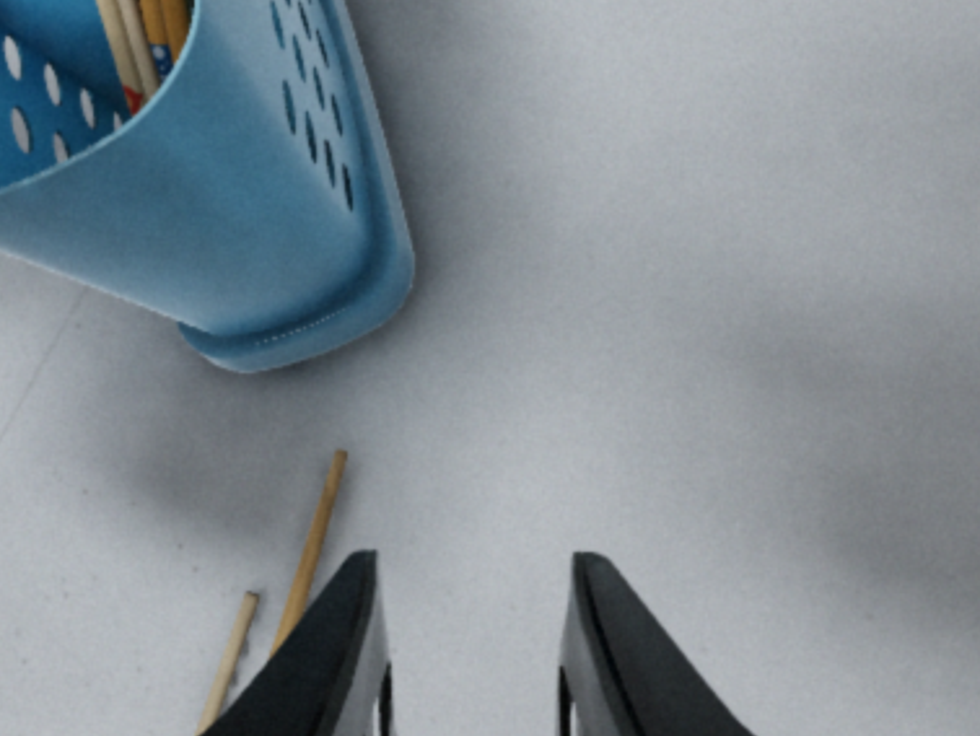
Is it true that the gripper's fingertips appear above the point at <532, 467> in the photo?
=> No.
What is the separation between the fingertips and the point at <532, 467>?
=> Looks like 6 inches.
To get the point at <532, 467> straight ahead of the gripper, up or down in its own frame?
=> Shift down.
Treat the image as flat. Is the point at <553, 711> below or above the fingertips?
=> The point at <553, 711> appears below the fingertips in the image.
